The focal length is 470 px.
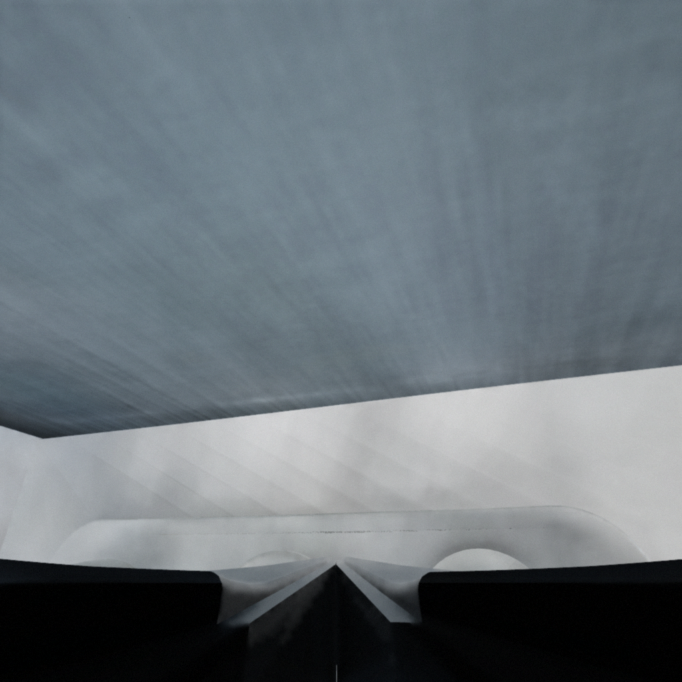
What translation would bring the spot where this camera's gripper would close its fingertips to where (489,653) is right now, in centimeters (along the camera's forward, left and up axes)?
(-5.2, -1.0, 2.3)

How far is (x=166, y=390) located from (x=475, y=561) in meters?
0.112

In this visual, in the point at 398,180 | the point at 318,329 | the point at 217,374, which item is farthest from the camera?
the point at 217,374

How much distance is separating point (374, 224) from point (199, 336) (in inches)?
2.40

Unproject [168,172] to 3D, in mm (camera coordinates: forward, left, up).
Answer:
(74, 27, 27)

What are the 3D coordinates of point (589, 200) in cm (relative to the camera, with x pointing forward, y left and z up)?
(7.6, -4.0, 2.3)

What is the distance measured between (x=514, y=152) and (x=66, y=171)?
2.71 inches

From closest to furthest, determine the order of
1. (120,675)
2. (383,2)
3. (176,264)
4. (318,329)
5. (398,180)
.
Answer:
(120,675)
(383,2)
(398,180)
(176,264)
(318,329)

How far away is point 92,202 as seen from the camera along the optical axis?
80 millimetres

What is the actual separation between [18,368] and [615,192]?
0.162m

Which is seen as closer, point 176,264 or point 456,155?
point 456,155

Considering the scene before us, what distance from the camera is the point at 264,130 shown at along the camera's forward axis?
0.218ft

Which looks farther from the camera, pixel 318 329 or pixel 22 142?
pixel 318 329

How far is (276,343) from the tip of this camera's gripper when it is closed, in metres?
0.062

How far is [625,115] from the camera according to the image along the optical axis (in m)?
0.062

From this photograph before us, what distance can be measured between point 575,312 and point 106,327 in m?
0.113

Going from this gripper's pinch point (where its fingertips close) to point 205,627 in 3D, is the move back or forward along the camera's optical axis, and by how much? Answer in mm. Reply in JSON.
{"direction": "back", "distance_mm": 44}

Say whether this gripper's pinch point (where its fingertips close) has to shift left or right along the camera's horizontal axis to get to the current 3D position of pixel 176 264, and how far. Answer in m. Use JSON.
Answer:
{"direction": "left", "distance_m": 0.032}

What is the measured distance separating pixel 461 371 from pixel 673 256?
0.060 m

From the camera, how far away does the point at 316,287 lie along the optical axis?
10.0cm

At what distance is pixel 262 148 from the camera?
6.9 centimetres

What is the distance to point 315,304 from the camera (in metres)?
0.106

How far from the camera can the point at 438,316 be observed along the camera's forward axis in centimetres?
10.9

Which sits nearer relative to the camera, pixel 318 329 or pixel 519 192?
pixel 519 192

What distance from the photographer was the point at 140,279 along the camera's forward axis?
10.0 centimetres

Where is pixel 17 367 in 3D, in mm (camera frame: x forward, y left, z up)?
(144, 99, -8)

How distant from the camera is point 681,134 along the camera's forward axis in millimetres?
65
